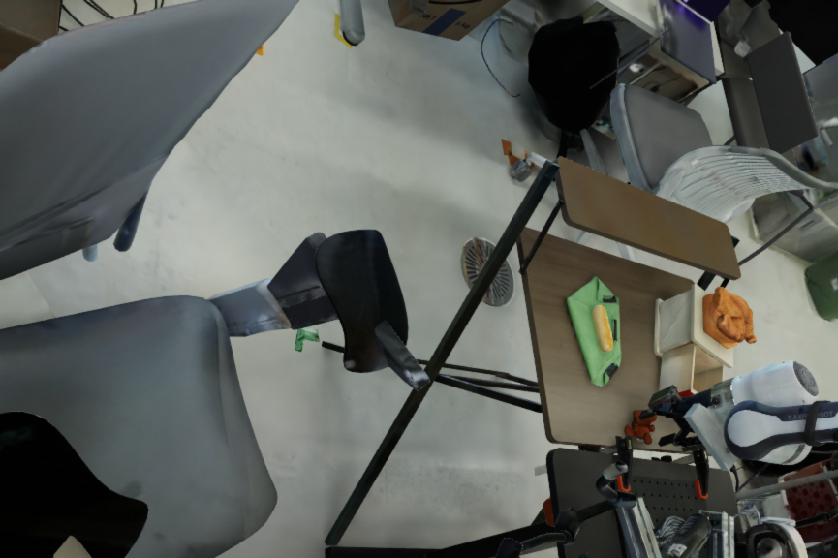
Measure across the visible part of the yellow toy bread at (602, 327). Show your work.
True span ≈ 10.0 cm
Edge pixels: (597, 305), (608, 351)
Span in the image = sqrt((608 - 597)^2 + (351 - 305)^2) = 47 px
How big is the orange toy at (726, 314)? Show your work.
True span ≈ 13.6 cm
Edge pixels: (723, 286), (731, 347)
Span in the image = sqrt((731 - 723)^2 + (347 - 286)^2) = 62 px
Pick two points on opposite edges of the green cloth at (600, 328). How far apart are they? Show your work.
True span ≈ 19.9 cm
Edge pixels: (587, 283), (614, 373)
Span in the image = sqrt((614 - 587)^2 + (373 - 283)^2) = 94 px
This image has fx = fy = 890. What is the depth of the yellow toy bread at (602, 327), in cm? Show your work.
Distance = focal length * true span / span in the image = 890 * 10.0 / 47 = 189.4 cm
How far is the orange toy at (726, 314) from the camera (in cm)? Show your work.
Distance = focal length * true span / span in the image = 890 * 13.6 / 62 = 195.2 cm
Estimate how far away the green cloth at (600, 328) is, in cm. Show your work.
Distance = focal length * true span / span in the image = 890 * 19.9 / 94 = 188.4 cm
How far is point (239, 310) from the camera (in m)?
1.449
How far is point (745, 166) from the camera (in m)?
2.579
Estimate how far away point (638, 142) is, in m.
2.794
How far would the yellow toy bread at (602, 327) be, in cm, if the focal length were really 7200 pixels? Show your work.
Distance = focal length * true span / span in the image = 7200 * 10.0 / 47 = 1531.9 cm
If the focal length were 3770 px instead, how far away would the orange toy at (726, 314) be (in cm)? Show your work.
Distance = focal length * true span / span in the image = 3770 * 13.6 / 62 = 827.0 cm
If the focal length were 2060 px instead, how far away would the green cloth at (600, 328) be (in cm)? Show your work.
Distance = focal length * true span / span in the image = 2060 * 19.9 / 94 = 436.1 cm
